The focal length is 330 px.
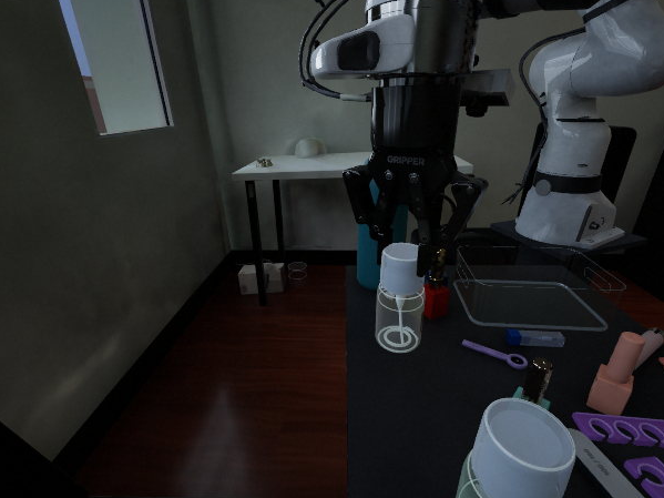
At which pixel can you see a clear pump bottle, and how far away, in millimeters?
(404, 286), 335 millimeters

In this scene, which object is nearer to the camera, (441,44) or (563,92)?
(441,44)

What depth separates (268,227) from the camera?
7.200ft

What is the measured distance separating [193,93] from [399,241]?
5.768 ft

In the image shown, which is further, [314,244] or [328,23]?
[314,244]

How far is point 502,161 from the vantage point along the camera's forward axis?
1.914 metres

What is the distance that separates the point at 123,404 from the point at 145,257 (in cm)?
55.9

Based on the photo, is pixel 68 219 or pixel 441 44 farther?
pixel 68 219

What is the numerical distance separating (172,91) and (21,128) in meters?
0.846

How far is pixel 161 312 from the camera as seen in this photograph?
58.23 inches

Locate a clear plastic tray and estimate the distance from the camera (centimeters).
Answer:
(555, 296), 41.5 centimeters

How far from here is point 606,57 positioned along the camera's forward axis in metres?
0.536

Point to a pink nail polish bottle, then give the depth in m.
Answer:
(611, 393), 0.309 m

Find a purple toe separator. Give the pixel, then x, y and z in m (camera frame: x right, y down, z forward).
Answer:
[634, 429], at (0.273, 0.163, 0.295)

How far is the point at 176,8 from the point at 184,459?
196.1 centimetres

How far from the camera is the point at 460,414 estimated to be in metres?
0.323

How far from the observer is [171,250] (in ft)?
5.129

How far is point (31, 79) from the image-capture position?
910mm

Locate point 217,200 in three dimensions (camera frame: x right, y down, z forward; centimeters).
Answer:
(-71.8, -30.7, 207.5)

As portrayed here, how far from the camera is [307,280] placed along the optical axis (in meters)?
2.080

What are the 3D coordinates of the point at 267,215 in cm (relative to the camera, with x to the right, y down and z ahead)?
(-42.1, -21.8, 216.0)
